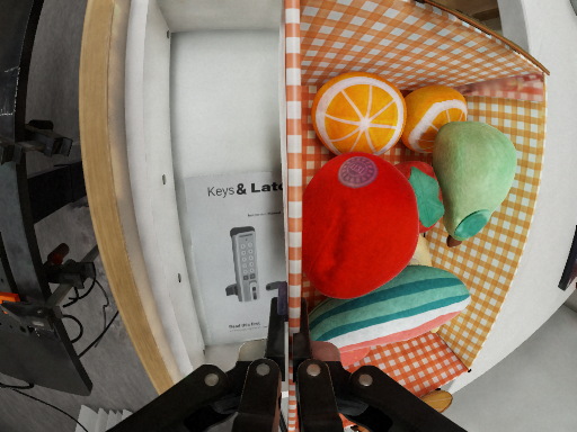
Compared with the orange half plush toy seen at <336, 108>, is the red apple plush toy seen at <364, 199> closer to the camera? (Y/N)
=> Y
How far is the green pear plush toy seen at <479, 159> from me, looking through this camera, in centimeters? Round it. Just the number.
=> 11
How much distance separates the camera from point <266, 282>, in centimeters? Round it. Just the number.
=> 30
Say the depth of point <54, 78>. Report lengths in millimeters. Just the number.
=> 644
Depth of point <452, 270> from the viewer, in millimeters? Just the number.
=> 204
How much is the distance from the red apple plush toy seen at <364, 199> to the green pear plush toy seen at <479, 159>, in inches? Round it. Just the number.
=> 3
